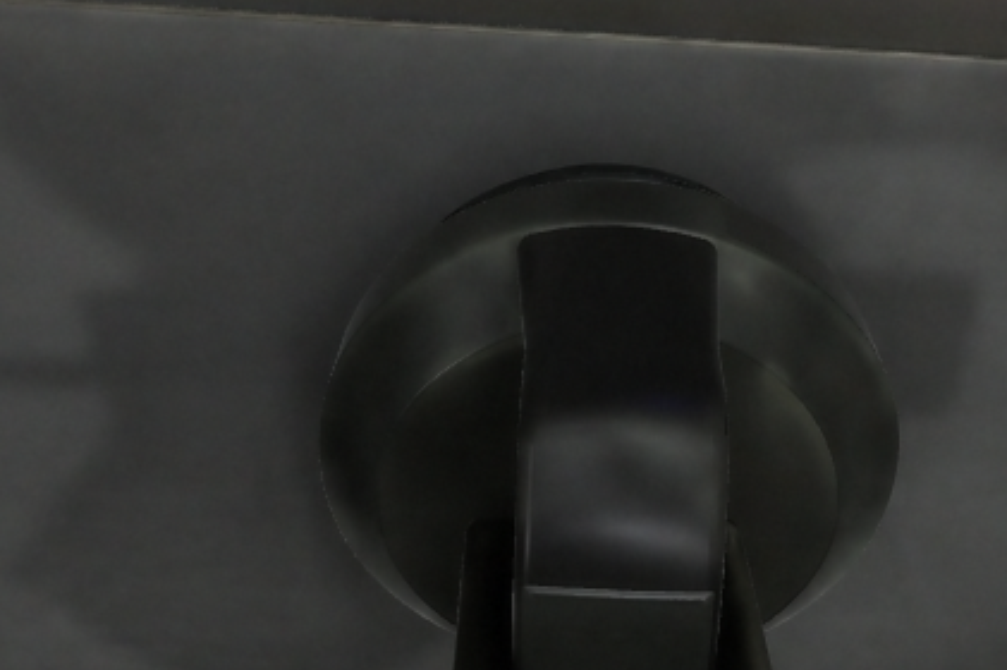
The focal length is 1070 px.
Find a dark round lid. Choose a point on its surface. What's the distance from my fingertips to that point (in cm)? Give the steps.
Where the fingertips would meet: at (601, 575), depth ≈ 12.5 cm
Dark round lid: at (615, 412), depth ≈ 9.6 cm
Ahead = object depth - fingertip depth = 9.6 - 12.5 = -2.9 cm
Right of the fingertips ≈ 0.0 cm
Down from the fingertips ≈ -2.5 cm
Distance = sqrt(ahead^2 + right^2 + down^2) = sqrt((-2.9)^2 + 0.0^2 + (-2.5)^2) = 3.8 cm
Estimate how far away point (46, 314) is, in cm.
16.1
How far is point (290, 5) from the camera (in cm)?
14.3
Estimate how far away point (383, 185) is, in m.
0.152
